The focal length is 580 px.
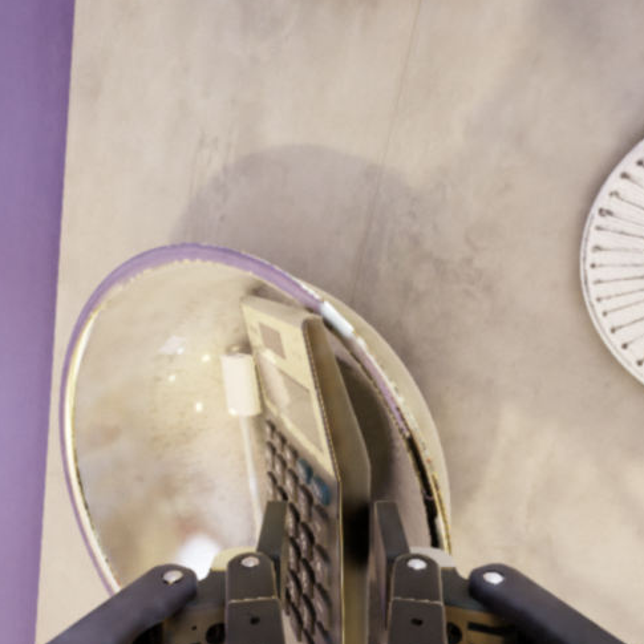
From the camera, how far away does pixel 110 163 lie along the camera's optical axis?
0.341 meters

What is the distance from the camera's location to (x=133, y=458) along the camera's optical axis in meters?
0.302

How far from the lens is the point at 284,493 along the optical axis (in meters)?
0.243

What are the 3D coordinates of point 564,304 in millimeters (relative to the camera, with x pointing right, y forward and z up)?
(90, 213, 6)

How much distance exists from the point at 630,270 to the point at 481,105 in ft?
0.265

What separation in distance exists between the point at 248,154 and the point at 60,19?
177mm

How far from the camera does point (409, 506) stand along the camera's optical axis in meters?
0.256

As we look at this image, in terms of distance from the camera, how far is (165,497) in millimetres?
308

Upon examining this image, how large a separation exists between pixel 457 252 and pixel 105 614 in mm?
171

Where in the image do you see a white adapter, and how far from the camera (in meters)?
(237,384), 0.268 meters

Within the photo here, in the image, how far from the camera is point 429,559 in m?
0.152

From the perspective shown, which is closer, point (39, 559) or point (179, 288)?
point (179, 288)

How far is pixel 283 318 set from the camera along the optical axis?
192 mm

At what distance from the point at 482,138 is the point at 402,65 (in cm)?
4.6

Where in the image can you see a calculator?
[320, 433]

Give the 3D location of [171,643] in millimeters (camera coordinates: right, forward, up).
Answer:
(-36, 141, -76)

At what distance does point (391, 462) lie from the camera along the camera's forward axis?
26.7cm

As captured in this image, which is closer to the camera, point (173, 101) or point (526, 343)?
point (526, 343)
